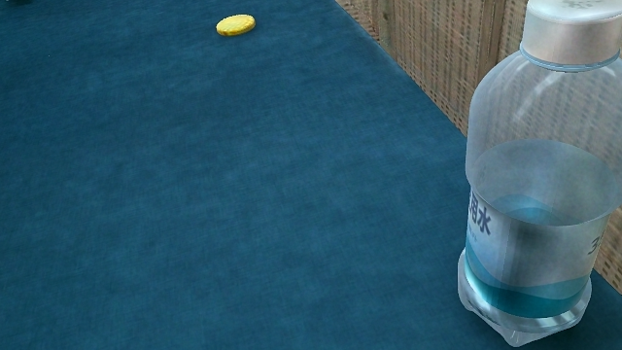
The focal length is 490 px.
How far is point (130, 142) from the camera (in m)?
0.443
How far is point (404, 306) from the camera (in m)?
0.271
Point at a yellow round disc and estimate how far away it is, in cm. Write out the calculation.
Location: (228, 25)
Edge pixels: (216, 30), (254, 20)
Size in pixels = √((254 - 216)² + (30 - 20)²) = 39 px
Actual size ≈ 4.8 cm
Distance = focal length × actual size / size in pixels = 490 × 4.8 / 39 = 60.3 cm
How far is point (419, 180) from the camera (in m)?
0.349
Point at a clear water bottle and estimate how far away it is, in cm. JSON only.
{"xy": [519, 268], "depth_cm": 20.5}
